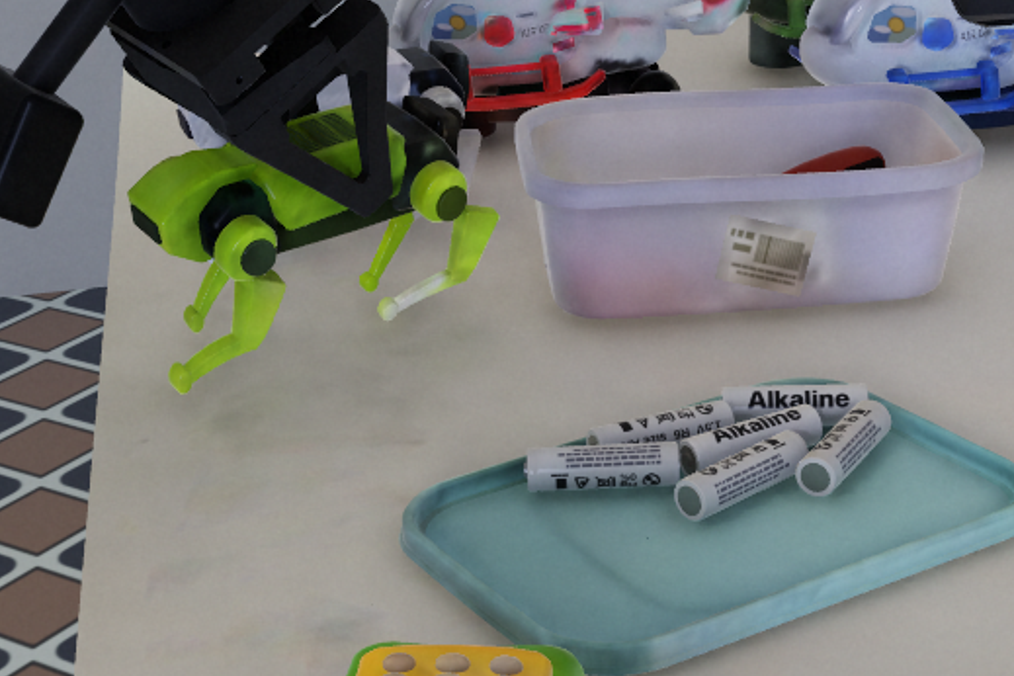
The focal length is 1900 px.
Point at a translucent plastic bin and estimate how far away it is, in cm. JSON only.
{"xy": [721, 213], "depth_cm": 72.1}
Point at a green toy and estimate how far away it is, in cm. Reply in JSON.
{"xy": [239, 215], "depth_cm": 66.8}
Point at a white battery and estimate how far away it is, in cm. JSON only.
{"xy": [829, 465], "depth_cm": 59.6}
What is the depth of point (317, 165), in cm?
66.3
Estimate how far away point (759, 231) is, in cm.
72.5
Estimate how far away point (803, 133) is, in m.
0.824
